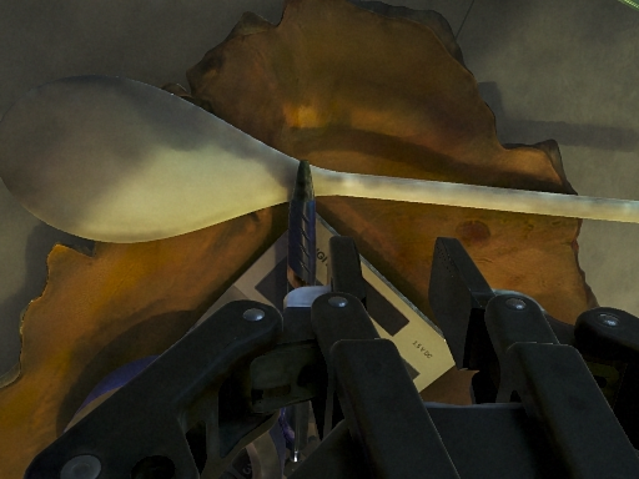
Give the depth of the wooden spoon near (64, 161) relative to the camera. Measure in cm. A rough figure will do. 21 cm
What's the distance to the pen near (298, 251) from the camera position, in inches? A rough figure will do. 9 in
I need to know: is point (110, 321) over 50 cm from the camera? no
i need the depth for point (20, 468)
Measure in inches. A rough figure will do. 10 in
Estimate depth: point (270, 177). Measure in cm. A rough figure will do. 22 cm
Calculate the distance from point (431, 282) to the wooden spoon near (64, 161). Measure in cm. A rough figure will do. 14 cm
